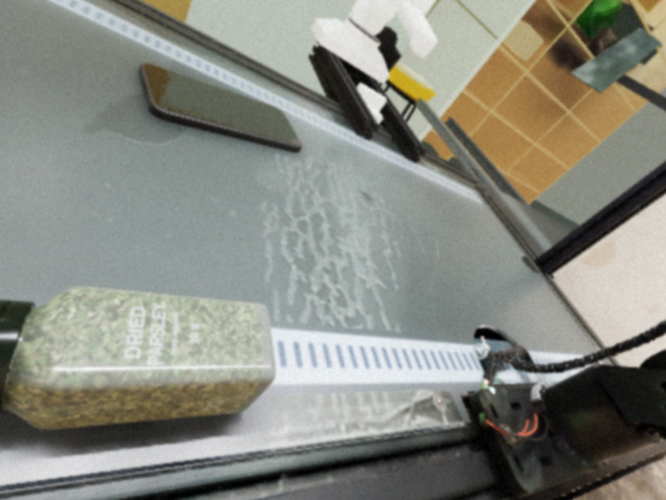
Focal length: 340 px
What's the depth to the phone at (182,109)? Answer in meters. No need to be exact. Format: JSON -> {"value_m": 0.31}
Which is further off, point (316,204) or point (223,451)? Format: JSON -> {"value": "point (316,204)"}
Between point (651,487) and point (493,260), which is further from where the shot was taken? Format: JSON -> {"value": "point (493,260)"}
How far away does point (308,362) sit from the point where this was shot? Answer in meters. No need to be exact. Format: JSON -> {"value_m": 0.22}
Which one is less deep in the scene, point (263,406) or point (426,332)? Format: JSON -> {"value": "point (263,406)"}
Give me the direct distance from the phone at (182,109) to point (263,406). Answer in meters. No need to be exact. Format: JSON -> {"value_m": 0.26}
